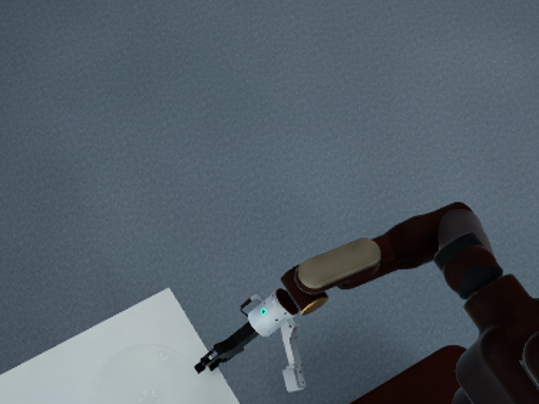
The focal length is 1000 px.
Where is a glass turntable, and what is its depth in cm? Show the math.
Position in the image: (141, 391)
Edges: (88, 401), (208, 401)
Size in the image = 208 − 88 = 120 px
True size ≈ 24.4 cm
Distance = focal length × true size ÷ size in the image = 1000 × 24.4 ÷ 120 = 203.3 cm
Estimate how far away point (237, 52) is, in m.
3.275
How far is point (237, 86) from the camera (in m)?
3.223
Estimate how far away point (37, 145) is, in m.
3.118
